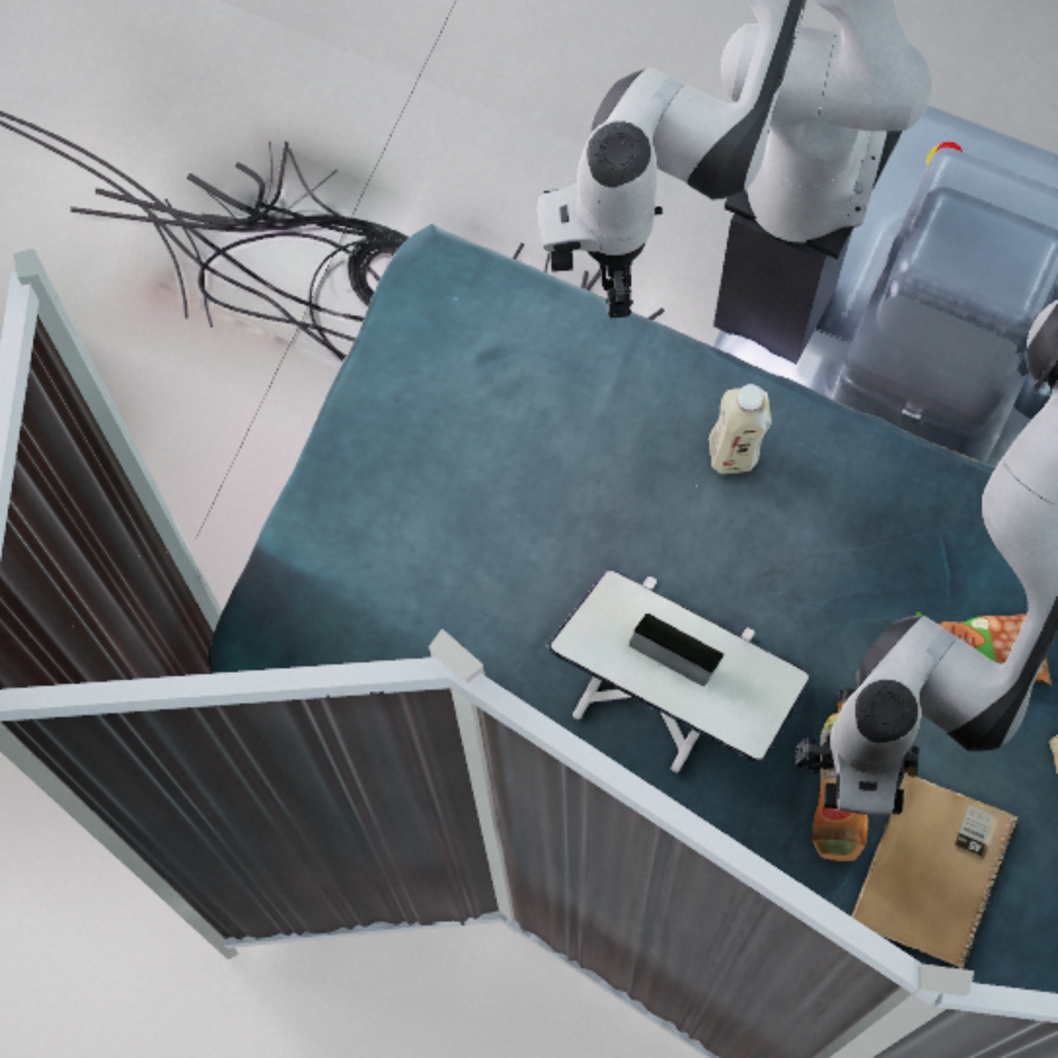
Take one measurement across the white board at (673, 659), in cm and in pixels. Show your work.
Actual span: about 30.1 cm
Endpoints: (575, 608), (788, 720)
Span in pixels = sqrt((788 - 575)^2 + (720 - 608)^2) = 241 px
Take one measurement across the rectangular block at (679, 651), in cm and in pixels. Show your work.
Actual span: about 11.2 cm
Endpoints: (635, 627), (715, 671)
Span in pixels = sqrt((715 - 635)^2 + (671 - 627)^2) = 91 px
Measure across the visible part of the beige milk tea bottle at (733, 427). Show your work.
Actual span: about 6.2 cm
Endpoints: (717, 422), (763, 438)
Span in pixels = sqrt((763 - 717)^2 + (438 - 422)^2) = 49 px
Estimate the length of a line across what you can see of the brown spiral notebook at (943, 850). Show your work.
Actual span: about 20.6 cm
Endpoints: (908, 946), (964, 795)
Span in pixels = sqrt((964 - 908)^2 + (946 - 795)^2) = 161 px
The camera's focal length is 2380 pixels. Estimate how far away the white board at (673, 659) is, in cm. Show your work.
Distance from the camera = focal length * actual span / span in pixels = 2380 * 30.1 / 241 = 297.3 cm
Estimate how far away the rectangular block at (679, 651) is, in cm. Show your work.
Distance from the camera = focal length * actual span / span in pixels = 2380 * 11.2 / 91 = 292.9 cm
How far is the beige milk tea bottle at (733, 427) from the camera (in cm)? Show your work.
Distance from the camera = focal length * actual span / span in pixels = 2380 * 6.2 / 49 = 301.1 cm
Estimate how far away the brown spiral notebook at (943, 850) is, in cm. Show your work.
Distance from the camera = focal length * actual span / span in pixels = 2380 * 20.6 / 161 = 304.5 cm
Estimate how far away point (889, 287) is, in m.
3.242
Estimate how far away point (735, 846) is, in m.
2.082
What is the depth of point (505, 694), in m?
2.128
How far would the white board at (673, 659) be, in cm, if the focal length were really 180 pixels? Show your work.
Distance from the camera = focal length * actual span / span in pixels = 180 * 30.1 / 241 = 22.5 cm
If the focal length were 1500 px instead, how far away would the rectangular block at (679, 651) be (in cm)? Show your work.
Distance from the camera = focal length * actual span / span in pixels = 1500 * 11.2 / 91 = 184.6 cm
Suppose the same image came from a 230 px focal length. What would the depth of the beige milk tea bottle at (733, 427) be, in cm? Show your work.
Distance from the camera = focal length * actual span / span in pixels = 230 * 6.2 / 49 = 29.1 cm
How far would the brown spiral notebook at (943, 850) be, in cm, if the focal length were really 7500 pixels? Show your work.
Distance from the camera = focal length * actual span / span in pixels = 7500 * 20.6 / 161 = 959.6 cm
